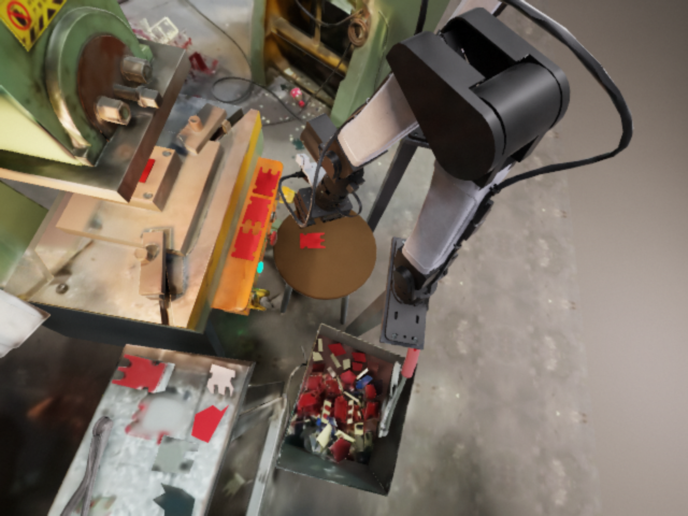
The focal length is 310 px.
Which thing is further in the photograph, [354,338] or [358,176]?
[354,338]

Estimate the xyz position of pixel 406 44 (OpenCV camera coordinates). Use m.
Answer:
(0.047, -0.161, 0.232)

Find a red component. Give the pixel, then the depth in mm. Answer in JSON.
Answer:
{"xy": [251, 241], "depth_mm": 697}

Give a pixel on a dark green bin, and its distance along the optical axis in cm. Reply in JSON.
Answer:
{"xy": [387, 463], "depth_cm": 69.9}

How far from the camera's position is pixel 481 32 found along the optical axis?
245 mm

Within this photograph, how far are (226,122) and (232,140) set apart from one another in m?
0.038

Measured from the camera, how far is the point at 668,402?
1.420 metres

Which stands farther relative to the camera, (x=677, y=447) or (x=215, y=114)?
(x=677, y=447)

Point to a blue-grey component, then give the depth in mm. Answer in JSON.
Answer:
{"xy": [176, 501], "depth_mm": 525}

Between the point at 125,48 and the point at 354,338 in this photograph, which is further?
the point at 354,338

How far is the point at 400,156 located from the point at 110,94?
0.692m

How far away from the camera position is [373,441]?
2.773 ft

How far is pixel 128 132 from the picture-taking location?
1.284ft

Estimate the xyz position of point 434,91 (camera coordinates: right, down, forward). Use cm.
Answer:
(6.9, -12.6, 23.3)

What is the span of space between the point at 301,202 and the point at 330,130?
14.9 centimetres

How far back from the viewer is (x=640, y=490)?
1279 mm

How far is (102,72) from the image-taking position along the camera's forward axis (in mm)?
352

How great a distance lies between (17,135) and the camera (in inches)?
13.08

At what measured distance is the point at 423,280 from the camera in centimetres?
44.8

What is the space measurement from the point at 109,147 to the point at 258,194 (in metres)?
0.371
